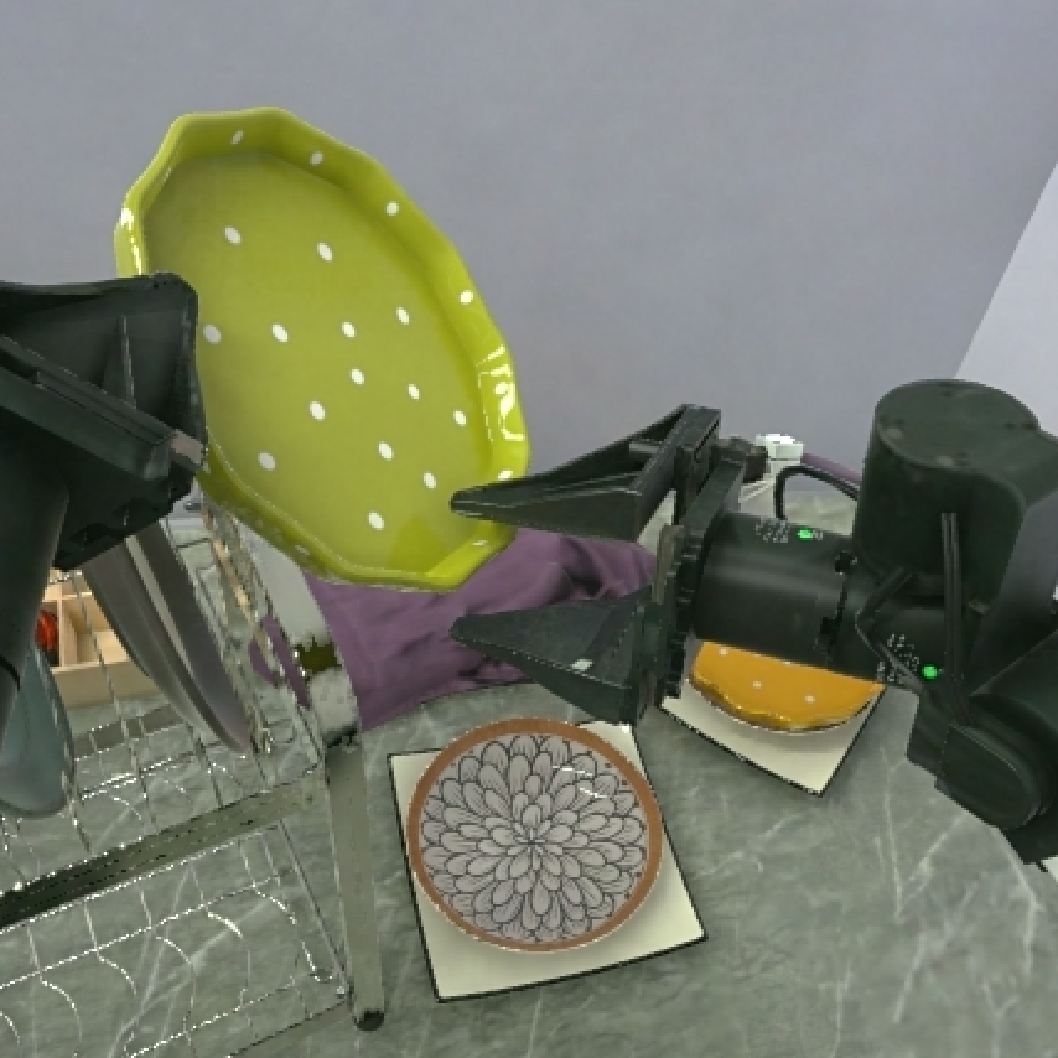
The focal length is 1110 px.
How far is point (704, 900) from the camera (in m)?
0.912
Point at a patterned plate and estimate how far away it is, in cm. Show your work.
Location: (561, 853)
Edge pixels: (406, 836), (664, 836)
Apparent size = 664 - 406 = 258 px
True size ≈ 20.5 cm
Distance from the camera = focal length · true size / apparent size = 1110 · 20.5 / 258 = 88.2 cm
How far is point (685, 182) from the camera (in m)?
0.910
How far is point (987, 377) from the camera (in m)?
1.080
